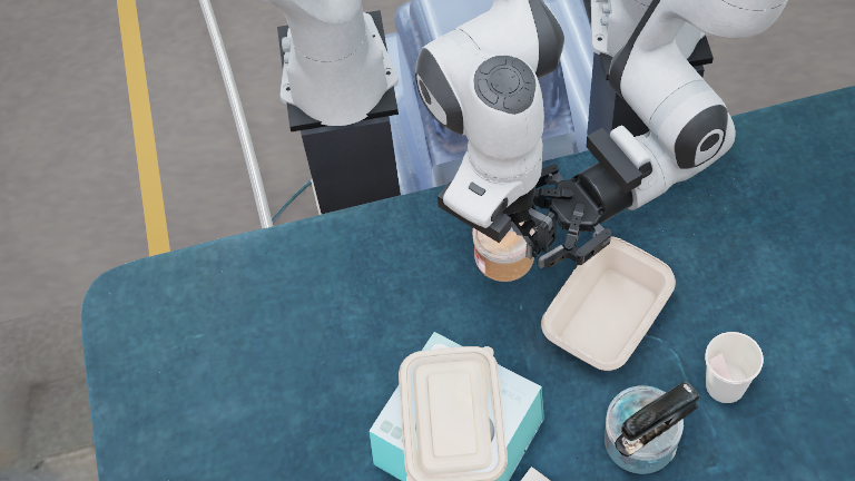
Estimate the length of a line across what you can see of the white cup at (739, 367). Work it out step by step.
Physical span ≈ 7.2 cm
Edge pixels: (707, 367), (761, 367)
Span in pixels = 761 - 707 = 54 px
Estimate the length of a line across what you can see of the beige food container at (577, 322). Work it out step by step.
Physical span ≈ 13.2 cm
Edge pixels: (570, 277), (648, 329)
Span in pixels = sqrt((648 - 570)^2 + (329 - 277)^2) = 94 px
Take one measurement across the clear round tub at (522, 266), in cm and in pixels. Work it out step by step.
Physical span ≈ 7.1 cm
Edge pixels: (476, 261), (528, 271)
Span in pixels = sqrt((528 - 476)^2 + (271 - 261)^2) = 53 px
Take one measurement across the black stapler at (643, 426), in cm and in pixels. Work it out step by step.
Physical span ≈ 12.3 cm
Edge pixels: (615, 446), (695, 390)
Span in pixels = sqrt((695 - 615)^2 + (446 - 390)^2) = 98 px
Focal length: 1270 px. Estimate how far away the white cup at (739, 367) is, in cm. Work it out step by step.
Distance = focal length * physical span / span in pixels = 1270 * 7.2 / 54 = 169.3 cm
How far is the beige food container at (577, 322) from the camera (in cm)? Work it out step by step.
Distance = focal length * physical span / span in pixels = 1270 * 13.2 / 94 = 178.3 cm
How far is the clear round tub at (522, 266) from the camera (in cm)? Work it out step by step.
Distance = focal length * physical span / span in pixels = 1270 * 7.1 / 53 = 170.1 cm
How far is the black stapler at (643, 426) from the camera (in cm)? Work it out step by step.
Distance = focal length * physical span / span in pixels = 1270 * 12.3 / 98 = 159.4 cm
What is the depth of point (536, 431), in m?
1.71
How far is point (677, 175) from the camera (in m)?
1.74
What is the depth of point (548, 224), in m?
1.57
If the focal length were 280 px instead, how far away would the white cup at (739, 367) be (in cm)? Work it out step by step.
Distance = focal length * physical span / span in pixels = 280 * 7.2 / 54 = 37.3 cm
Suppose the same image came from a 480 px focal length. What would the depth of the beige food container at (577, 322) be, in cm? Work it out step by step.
Distance = focal length * physical span / span in pixels = 480 * 13.2 / 94 = 67.4 cm
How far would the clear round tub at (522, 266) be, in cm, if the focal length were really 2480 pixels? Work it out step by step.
Distance = focal length * physical span / span in pixels = 2480 * 7.1 / 53 = 332.2 cm
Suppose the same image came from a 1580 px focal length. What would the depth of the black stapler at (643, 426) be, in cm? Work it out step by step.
Distance = focal length * physical span / span in pixels = 1580 * 12.3 / 98 = 198.3 cm
